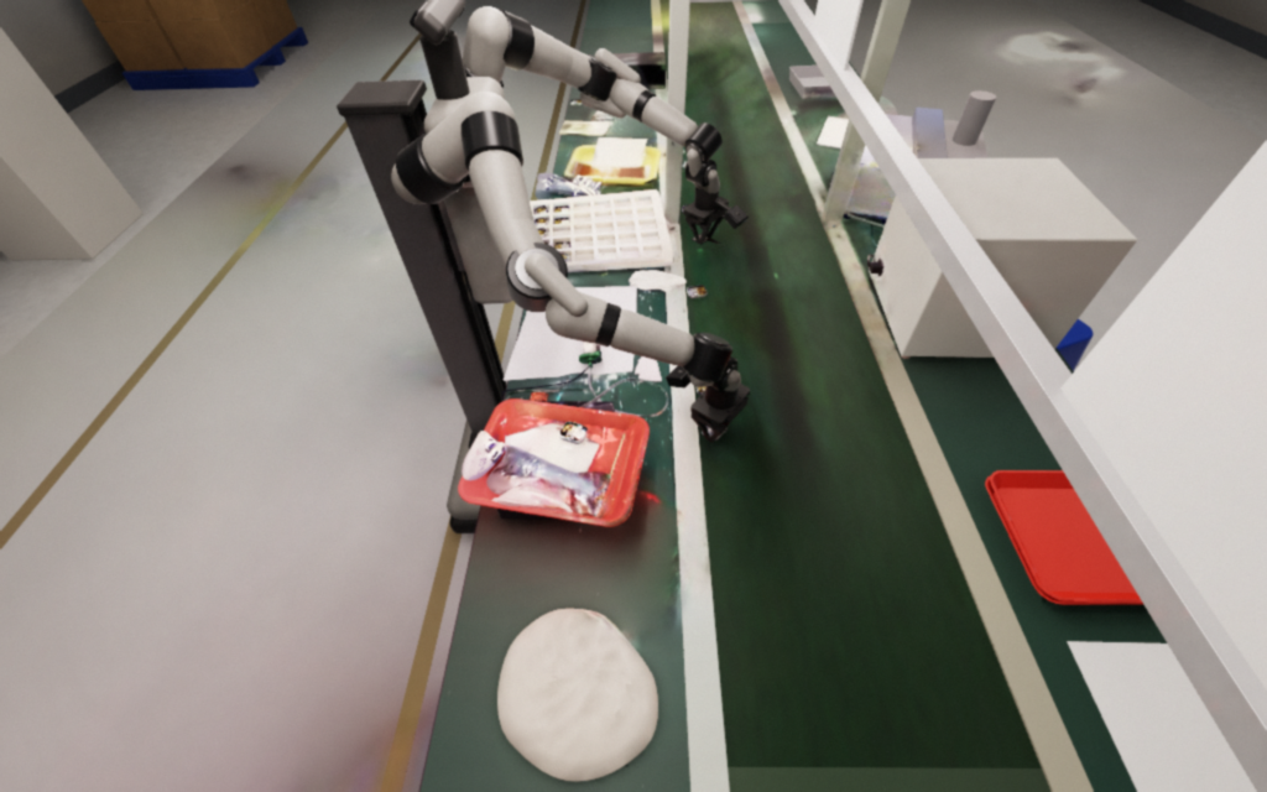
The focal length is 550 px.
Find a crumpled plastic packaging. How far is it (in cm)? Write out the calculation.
Location: (512, 473)
Edges: (496, 467), (603, 498)
Size in the image = √((603 − 496)² + (498 − 467)²) = 111 px
Real size ≈ 19.3 cm
Depth = focal length × real size / size in the image = 550 × 19.3 / 111 = 95.6 cm
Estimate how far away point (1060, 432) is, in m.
0.38
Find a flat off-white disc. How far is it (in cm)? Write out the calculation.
Location: (568, 691)
Edges: (520, 633), (628, 762)
Size in the image = √((628 − 520)² + (762 − 633)²) = 168 px
Real size ≈ 22.2 cm
Depth = focal length × real size / size in the image = 550 × 22.2 / 168 = 72.7 cm
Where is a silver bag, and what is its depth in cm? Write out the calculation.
Location: (571, 187)
Edges: (536, 186), (600, 186)
Size in the image = 600 − 536 = 64 px
Real size ≈ 20.6 cm
Depth = focal length × real size / size in the image = 550 × 20.6 / 64 = 177.0 cm
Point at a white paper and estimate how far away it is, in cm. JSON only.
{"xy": [561, 452], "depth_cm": 95.4}
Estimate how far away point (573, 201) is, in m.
1.61
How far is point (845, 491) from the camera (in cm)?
97.0
